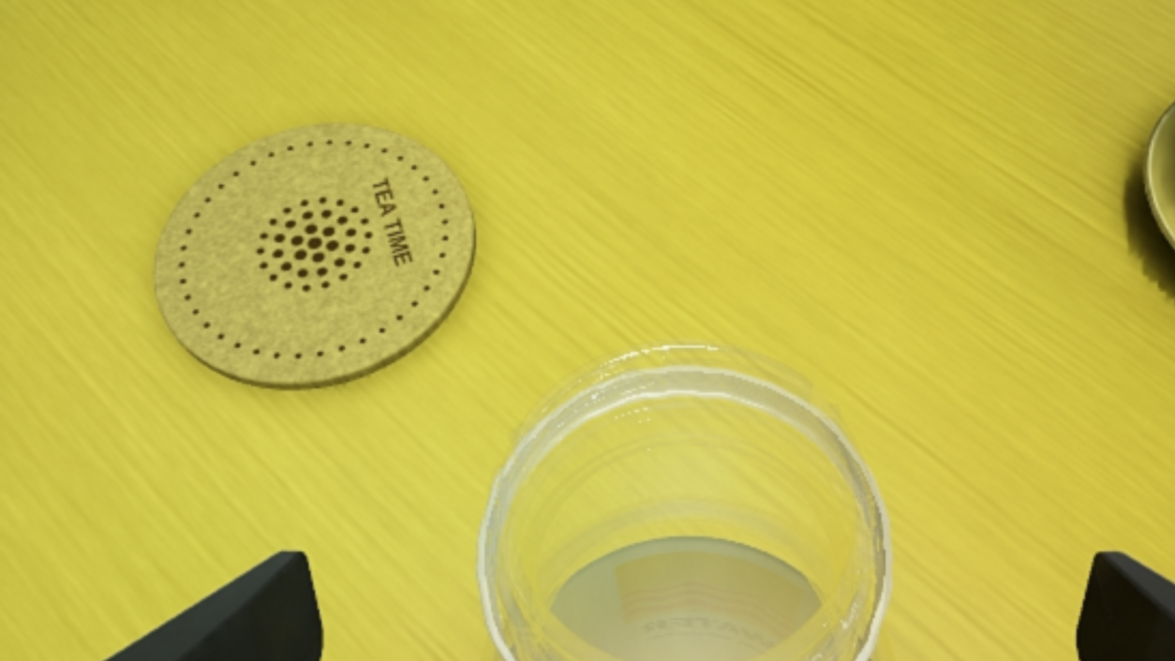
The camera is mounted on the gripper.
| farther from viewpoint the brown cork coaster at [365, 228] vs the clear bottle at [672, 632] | brown cork coaster |
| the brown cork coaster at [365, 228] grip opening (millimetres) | 94 |
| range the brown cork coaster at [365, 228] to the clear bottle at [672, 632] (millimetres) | 173 |
